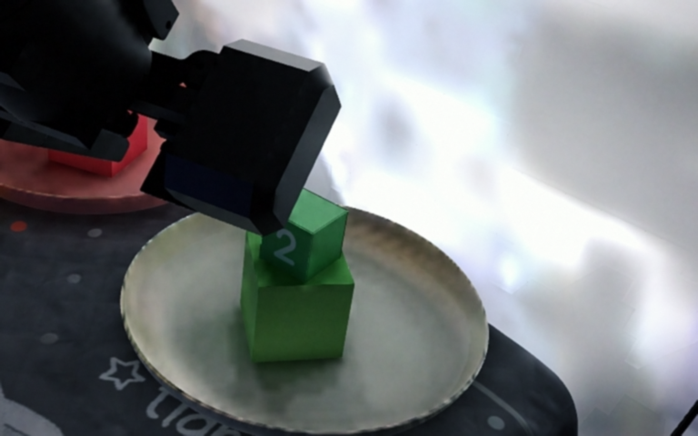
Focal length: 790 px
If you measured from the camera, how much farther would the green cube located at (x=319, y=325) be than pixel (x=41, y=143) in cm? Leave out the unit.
7.8
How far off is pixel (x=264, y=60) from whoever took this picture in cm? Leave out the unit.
26.9
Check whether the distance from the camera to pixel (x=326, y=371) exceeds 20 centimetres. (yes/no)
yes
